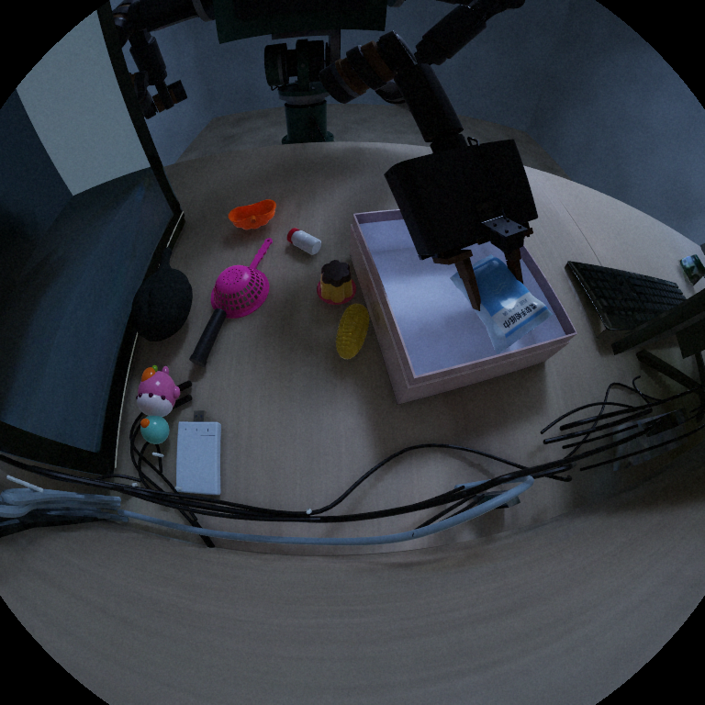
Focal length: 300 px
How far back from the lens is the blue tissue pack at (509, 307)? Round it.

approx. 27 centimeters

what is distance of the small white box at (194, 472) to the camera
Round it.

approx. 24 centimeters

I want to know how far pixel (423, 328) is from the camera. Round it.

approx. 32 centimeters

Which is the closer of the two, the pink toy strainer at (240, 285) or pixel (421, 444)?

pixel (421, 444)

Please report how much more distance separates the camera from pixel (437, 285) than from pixel (33, 435). Round it.

approx. 21 centimeters

How far is pixel (120, 404) from me, looking through this camera? Round it.

approx. 26 centimeters

What depth does the camera see pixel (146, 142) at? Round it.

approx. 24 centimeters

distance from camera to pixel (332, 84)? Round it.

approx. 22 centimeters

